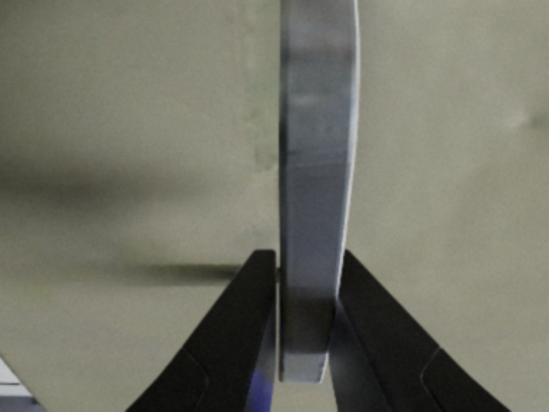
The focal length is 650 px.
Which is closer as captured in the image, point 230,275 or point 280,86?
point 280,86

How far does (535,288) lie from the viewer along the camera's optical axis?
160mm

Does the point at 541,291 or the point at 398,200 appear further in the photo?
the point at 541,291

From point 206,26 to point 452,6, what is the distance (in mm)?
37

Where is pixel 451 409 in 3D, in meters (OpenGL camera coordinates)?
(0.021, -0.024, -0.076)

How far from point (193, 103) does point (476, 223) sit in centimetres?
6.6

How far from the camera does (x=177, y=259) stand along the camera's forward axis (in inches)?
6.06

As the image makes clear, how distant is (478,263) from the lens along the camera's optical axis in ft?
0.496

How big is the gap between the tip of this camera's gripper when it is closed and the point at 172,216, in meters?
0.032

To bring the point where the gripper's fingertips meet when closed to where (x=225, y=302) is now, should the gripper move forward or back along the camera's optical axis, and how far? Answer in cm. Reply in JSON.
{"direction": "back", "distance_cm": 2.3}

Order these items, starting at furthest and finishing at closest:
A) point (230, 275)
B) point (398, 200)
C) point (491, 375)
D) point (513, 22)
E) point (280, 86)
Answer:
point (491, 375), point (230, 275), point (398, 200), point (513, 22), point (280, 86)

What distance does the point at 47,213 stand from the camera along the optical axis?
5.53 inches

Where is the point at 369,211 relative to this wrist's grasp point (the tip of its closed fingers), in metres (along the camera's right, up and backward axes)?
(0.016, 0.012, -0.013)

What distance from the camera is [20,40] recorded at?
10.2 cm

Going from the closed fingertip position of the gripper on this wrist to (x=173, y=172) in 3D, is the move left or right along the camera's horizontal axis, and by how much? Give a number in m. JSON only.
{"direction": "left", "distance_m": 0.024}

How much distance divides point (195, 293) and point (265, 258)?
0.189 feet

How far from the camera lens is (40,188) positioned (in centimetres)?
13.3

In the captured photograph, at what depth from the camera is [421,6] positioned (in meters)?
0.095

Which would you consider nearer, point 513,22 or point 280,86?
point 280,86

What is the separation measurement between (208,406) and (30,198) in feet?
0.255

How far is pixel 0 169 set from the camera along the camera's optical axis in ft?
0.421

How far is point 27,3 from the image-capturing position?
0.096 meters

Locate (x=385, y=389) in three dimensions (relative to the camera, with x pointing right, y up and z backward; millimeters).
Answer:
(14, -23, -80)

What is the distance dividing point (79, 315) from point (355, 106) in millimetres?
130

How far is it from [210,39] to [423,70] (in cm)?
3.4

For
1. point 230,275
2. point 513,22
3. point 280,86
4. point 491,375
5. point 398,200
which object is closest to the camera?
point 280,86

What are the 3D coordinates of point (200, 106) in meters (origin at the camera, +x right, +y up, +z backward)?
(-0.013, 0.017, -0.113)
